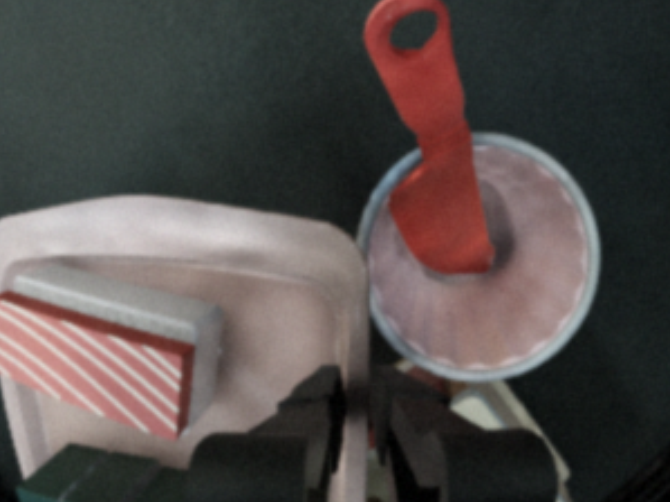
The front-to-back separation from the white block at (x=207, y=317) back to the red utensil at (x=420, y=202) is 6.6 cm.
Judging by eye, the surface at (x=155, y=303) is 14.4 cm from the camera.
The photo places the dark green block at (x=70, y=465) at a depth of 15.9 cm.
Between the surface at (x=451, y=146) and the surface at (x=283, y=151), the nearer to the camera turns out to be the surface at (x=451, y=146).
